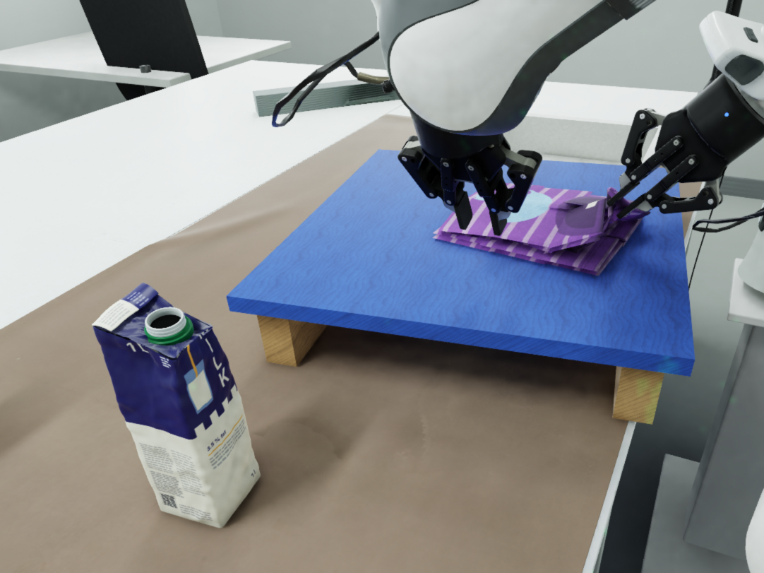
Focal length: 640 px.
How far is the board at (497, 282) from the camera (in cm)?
73.8
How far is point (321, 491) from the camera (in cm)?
59.8
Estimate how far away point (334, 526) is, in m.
0.564
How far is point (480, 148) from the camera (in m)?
0.534
